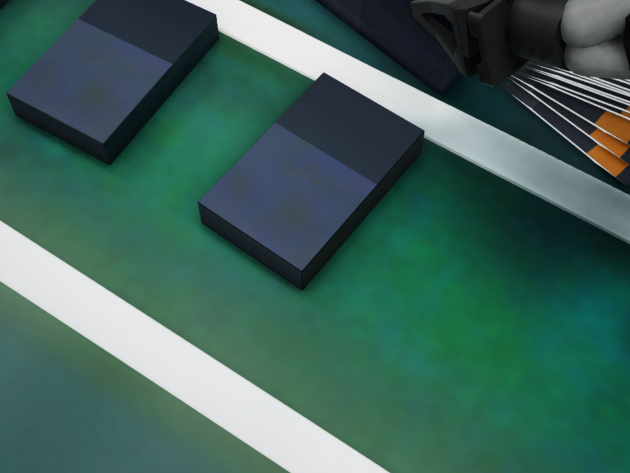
**What's the distance to the dark navy box located at <135, 66> from the camera position? Use millimeters. Tell me briefly.**
I'd say 878 millimeters.

**I want the one farther from the camera, pixel <544, 9> or pixel <80, 130>. Tell me briefly.**
Pixel <80, 130>, I'd say.

**Find the distance between pixel <418, 427> and the camera. Use millimeters. Tell me briefly.**
Around 740 millimeters.

